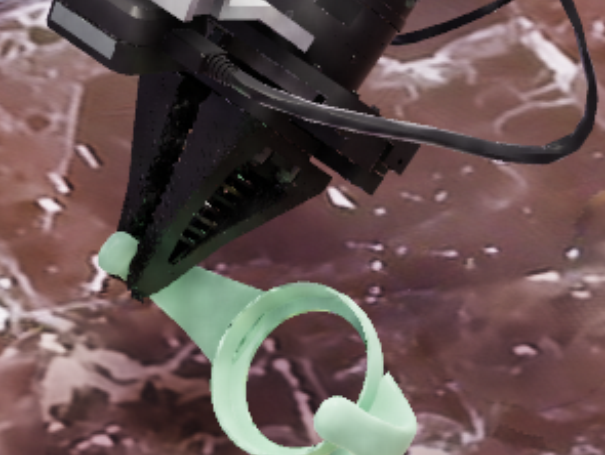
please estimate depth for the green bottle handle at [206, 304]
Around 44.5 in.
What is the distance between the camera and the spot at [93, 191]?
Around 50.0 in.
Please report the distance between the lens and the spot at [74, 441].
Around 45.3 in.
Measure how far the spot at [177, 345] and the spot at [74, 441] are from each other.
Around 2.7 in.
At what distance from the camera does the spot at [560, 175] appear?
Around 51.0 in.
